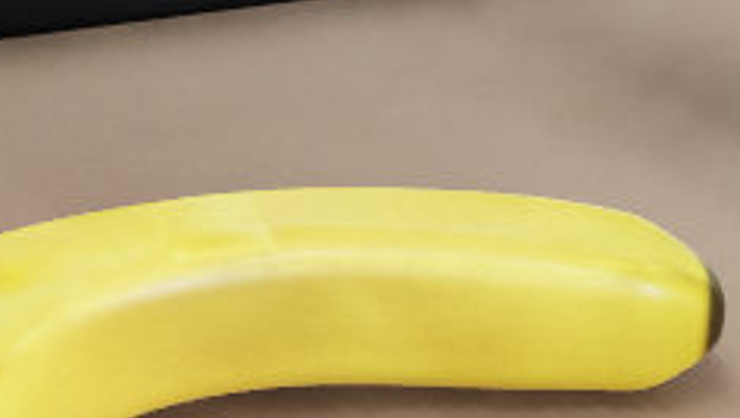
<question>Does pixel 491,350 lie beyond 0.24 meters of the camera? Format: JSON</question>
<answer>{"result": true}</answer>
<question>What is the depth value of pixel 60,151 (m)? Format: JSON</question>
<answer>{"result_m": 0.424}</answer>
<question>Say the depth of pixel 204,382. [m] Format: JSON</question>
<answer>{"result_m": 0.308}</answer>
<question>please estimate depth for pixel 394,67
[m] Format: JSON</question>
<answer>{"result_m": 0.484}</answer>
<question>distance from camera to pixel 482,279 (m)? Format: JSON</question>
<answer>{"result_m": 0.309}</answer>
<question>how far away is pixel 182,319 from pixel 526,123
[m] Format: JSON</question>
<answer>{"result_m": 0.177}</answer>
